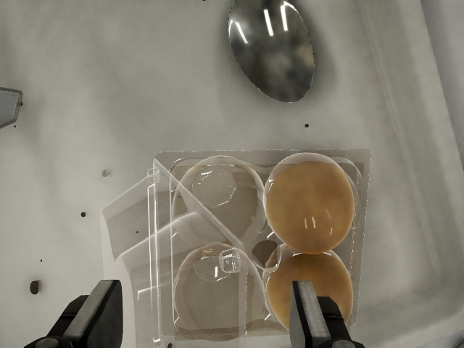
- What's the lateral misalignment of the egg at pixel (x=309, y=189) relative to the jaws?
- 45 millimetres right.
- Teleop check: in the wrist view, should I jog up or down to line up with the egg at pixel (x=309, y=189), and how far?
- 21 millimetres up.
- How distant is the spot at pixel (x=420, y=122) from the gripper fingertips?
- Around 167 millimetres.
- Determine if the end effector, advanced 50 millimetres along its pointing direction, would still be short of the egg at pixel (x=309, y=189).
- Yes.
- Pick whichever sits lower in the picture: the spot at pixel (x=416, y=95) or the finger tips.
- The finger tips.
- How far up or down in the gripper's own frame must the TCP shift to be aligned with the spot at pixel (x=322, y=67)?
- 75 millimetres up.
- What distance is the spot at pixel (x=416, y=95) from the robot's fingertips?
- Around 166 millimetres.
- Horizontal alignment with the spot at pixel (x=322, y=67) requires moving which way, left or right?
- Right.
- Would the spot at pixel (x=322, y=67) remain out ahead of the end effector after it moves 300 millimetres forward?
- No.
